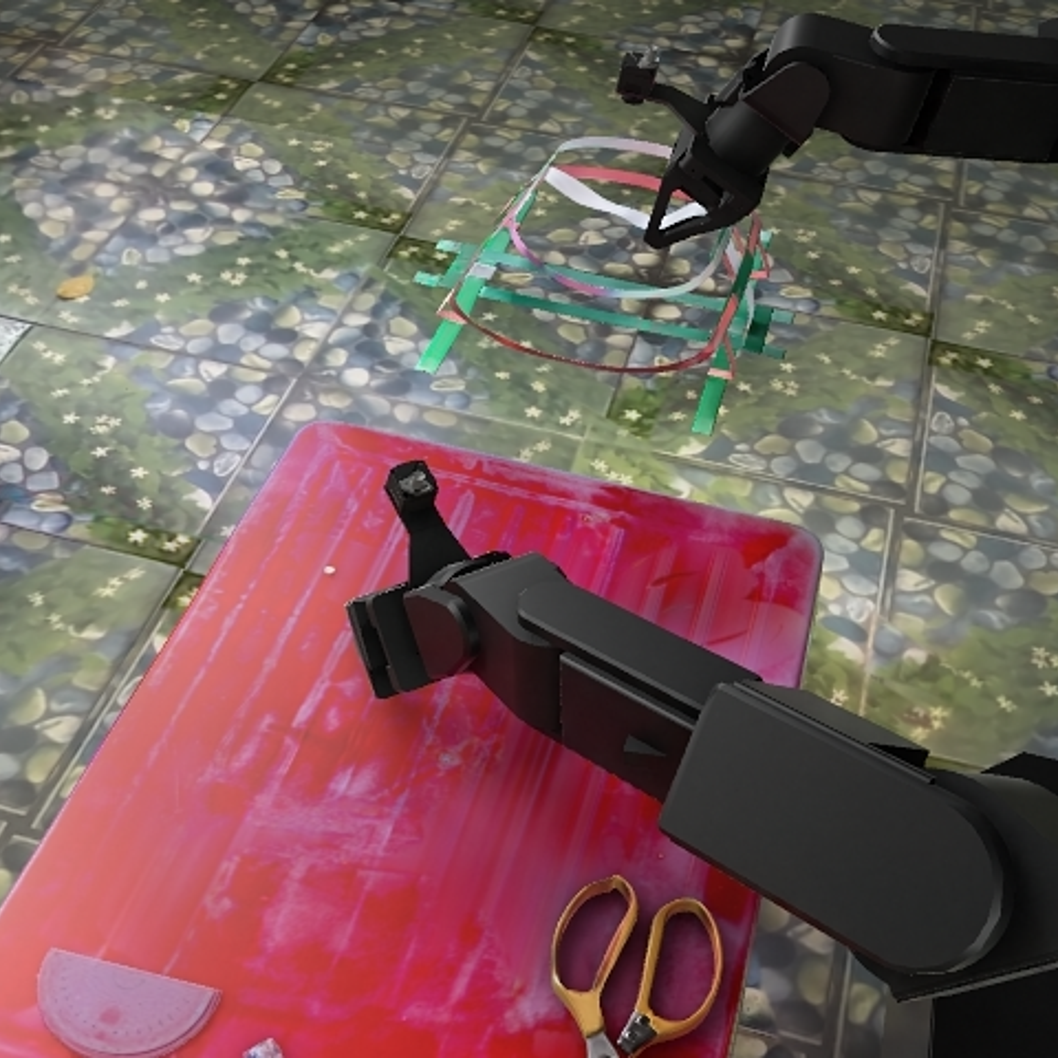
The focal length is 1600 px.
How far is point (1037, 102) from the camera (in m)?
1.116
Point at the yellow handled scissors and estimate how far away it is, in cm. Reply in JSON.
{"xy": [640, 1037], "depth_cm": 88.5}
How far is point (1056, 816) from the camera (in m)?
0.723
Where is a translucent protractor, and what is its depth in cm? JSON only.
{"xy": [124, 1026], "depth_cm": 88.9}
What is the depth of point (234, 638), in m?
1.117
